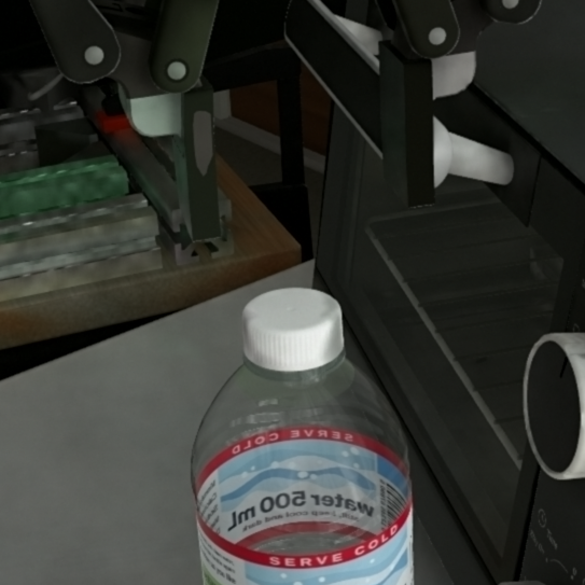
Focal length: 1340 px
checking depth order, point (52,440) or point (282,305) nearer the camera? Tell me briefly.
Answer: Going with point (282,305).
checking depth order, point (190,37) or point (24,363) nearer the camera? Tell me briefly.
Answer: Going with point (190,37).
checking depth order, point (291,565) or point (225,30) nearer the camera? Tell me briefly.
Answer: Going with point (291,565).
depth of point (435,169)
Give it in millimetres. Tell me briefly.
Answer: Close to 427 mm.
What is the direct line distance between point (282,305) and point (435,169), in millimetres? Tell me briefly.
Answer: Straight line: 92 mm.
